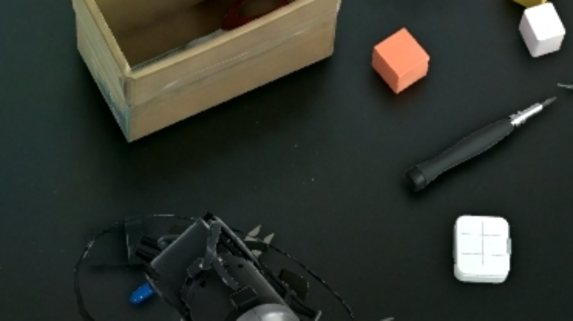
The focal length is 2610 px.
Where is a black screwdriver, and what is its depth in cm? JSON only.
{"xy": [468, 145], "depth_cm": 217.9}
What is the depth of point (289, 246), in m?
2.154
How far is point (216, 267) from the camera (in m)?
1.734
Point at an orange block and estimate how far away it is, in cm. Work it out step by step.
Pixel: (403, 53)
Endpoints: (380, 74), (421, 46)
Apparent size = √((421 − 380)² + (74 − 46)²) = 50 px
Physical size ≈ 4.4 cm
Depth = focal length × physical size ÷ apparent size = 2610 × 4.4 ÷ 50 = 229.7 cm
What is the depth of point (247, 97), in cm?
221.9
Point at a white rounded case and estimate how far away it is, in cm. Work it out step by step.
Pixel: (481, 233)
Endpoints: (482, 216), (482, 282)
Apparent size = 282 − 216 = 66 px
Physical size ≈ 5.5 cm
Depth = focal length × physical size ÷ apparent size = 2610 × 5.5 ÷ 66 = 217.5 cm
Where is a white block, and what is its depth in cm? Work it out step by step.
Pixel: (550, 36)
Endpoints: (523, 38), (560, 21)
Apparent size = √((560 − 523)² + (38 − 21)²) = 41 px
Physical size ≈ 3.5 cm
Depth = focal length × physical size ÷ apparent size = 2610 × 3.5 ÷ 41 = 222.8 cm
